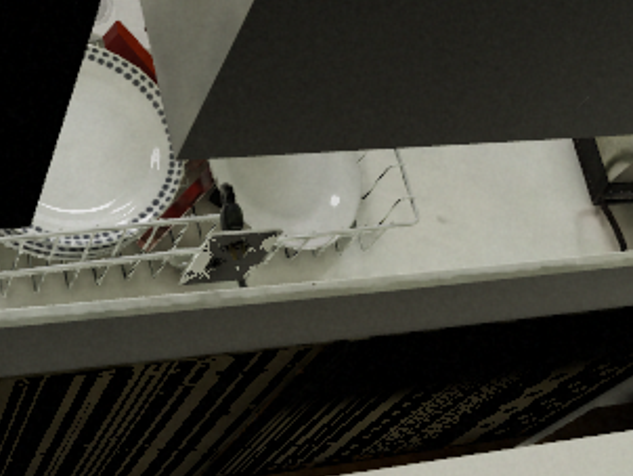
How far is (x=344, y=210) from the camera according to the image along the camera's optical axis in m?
1.630

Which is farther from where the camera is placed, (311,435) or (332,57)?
(311,435)

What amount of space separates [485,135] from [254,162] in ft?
1.626

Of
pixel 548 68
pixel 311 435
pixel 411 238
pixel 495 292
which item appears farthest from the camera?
pixel 311 435

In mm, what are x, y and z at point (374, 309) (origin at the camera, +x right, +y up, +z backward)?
(66, -82, -1491)

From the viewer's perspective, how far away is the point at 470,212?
67.52 inches

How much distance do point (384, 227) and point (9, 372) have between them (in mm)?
468

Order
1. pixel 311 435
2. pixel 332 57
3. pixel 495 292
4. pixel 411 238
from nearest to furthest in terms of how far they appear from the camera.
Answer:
pixel 332 57 < pixel 495 292 < pixel 411 238 < pixel 311 435

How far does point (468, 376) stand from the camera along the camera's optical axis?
1964 millimetres

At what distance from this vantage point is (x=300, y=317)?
1.458 meters

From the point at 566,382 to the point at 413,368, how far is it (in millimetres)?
414

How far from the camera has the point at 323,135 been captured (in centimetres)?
107.0

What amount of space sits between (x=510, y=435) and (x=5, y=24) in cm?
177.2

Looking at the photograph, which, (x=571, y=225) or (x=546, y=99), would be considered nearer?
(x=546, y=99)

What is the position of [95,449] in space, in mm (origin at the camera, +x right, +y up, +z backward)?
(-316, -302, -1825)

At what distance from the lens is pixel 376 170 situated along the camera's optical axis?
1693 mm

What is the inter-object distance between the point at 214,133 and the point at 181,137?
2.8 centimetres

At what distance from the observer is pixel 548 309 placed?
1662mm

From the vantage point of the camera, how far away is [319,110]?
1027 mm

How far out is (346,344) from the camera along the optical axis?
5.456ft

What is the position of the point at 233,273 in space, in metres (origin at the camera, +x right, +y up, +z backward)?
(-0.084, -0.036, -1.311)

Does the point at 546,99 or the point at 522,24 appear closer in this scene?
the point at 522,24

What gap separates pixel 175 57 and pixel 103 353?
1.600 feet
